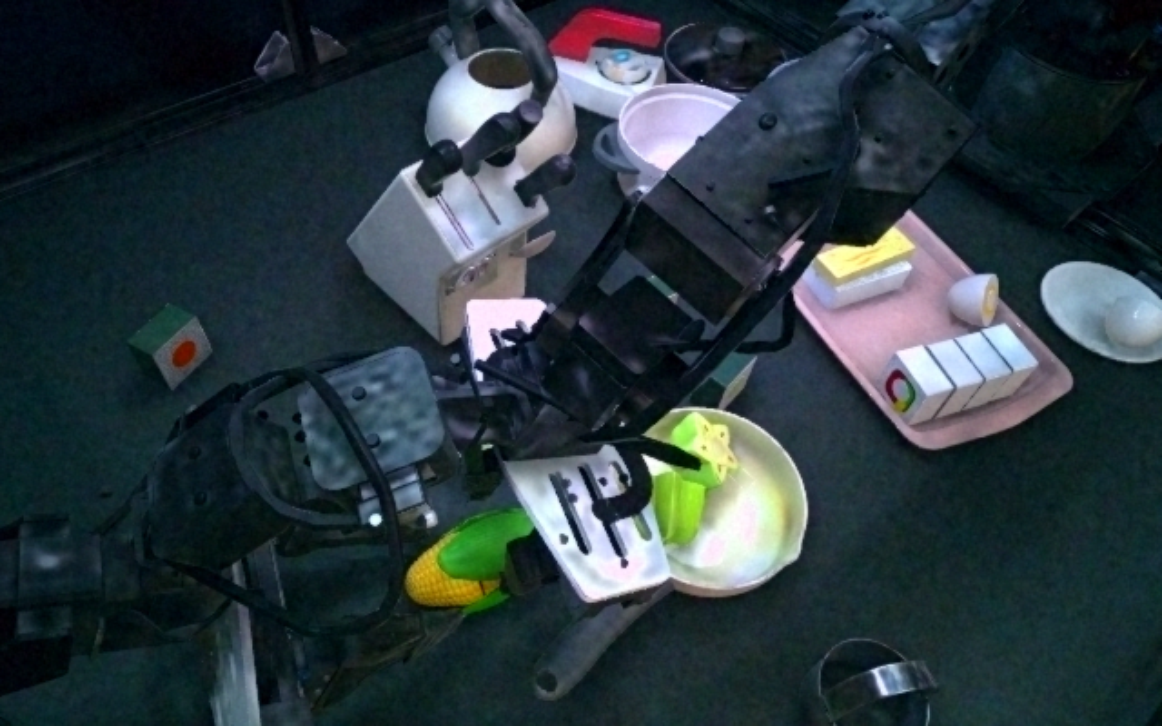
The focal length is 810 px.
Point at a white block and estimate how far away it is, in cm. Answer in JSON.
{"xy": [923, 391], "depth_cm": 51.2}
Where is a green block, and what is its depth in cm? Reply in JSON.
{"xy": [186, 343], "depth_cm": 50.2}
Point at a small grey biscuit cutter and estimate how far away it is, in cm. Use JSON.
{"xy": [915, 681], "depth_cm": 36.7}
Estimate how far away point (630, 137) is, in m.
0.662
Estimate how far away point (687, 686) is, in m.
0.428
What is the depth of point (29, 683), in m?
0.305
